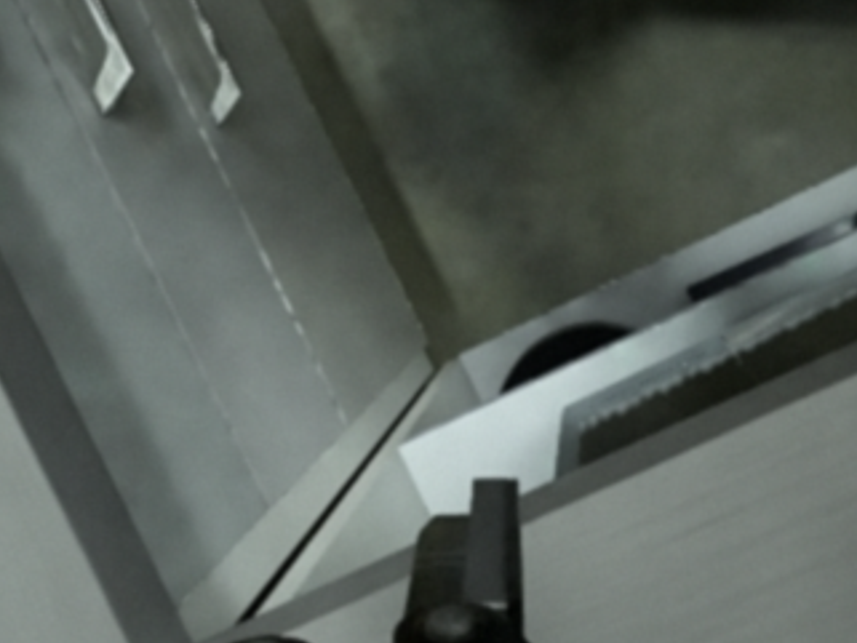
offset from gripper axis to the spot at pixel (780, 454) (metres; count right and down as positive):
(+0.05, +0.06)
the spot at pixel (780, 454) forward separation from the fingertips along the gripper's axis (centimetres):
18
